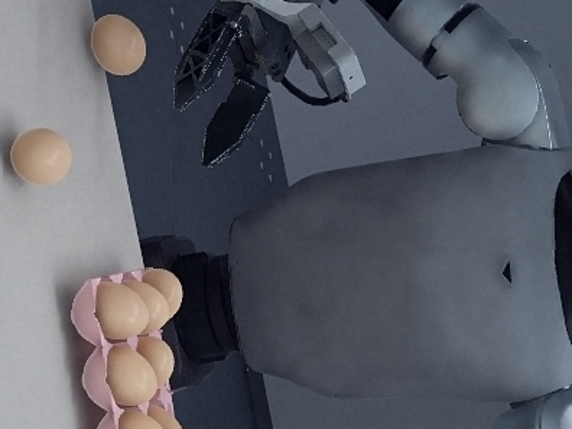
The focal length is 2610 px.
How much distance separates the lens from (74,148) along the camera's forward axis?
1.910 metres

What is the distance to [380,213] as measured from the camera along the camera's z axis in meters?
2.108

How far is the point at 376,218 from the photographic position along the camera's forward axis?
2.109 meters

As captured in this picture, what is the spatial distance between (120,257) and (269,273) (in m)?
0.223

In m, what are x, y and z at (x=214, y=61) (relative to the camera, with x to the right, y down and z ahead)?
(-0.051, -0.109, 1.859)

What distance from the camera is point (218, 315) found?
2204 mm

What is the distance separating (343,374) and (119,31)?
0.369 metres

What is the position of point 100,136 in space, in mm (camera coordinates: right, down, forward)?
(-140, -59, 1966)

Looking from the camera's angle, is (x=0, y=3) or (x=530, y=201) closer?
(x=0, y=3)

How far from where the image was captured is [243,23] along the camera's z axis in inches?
73.63

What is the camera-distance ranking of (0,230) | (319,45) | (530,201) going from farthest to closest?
(530,201), (319,45), (0,230)

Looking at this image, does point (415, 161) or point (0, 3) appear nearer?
point (0, 3)

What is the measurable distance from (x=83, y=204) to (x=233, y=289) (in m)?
0.299

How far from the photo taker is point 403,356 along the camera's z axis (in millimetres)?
2107

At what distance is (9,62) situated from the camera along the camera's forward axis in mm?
1816

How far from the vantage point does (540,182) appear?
207.5 centimetres

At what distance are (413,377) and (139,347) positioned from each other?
322 millimetres
